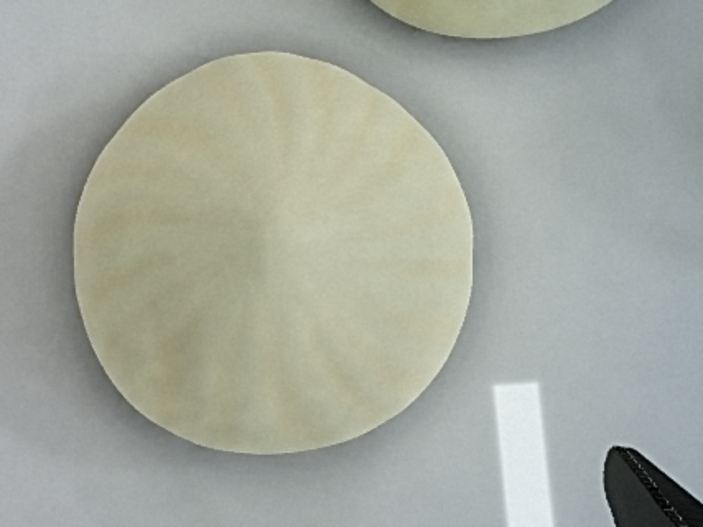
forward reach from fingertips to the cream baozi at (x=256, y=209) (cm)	5
